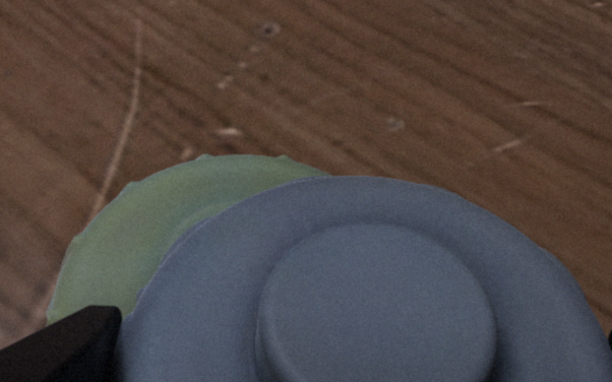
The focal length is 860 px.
camera range to the surface at (549, 294) = 10.6 cm
3D dist the surface at (426, 27) to the surface at (184, 193) = 10.7 cm
distance camera to the surface at (426, 27) = 23.5 cm
the surface at (210, 61) compared to the surface at (532, 358), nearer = the surface at (532, 358)
estimated depth of the surface at (592, 271) = 19.0 cm
nearer of the surface at (531, 58) and the surface at (184, 193) = the surface at (184, 193)
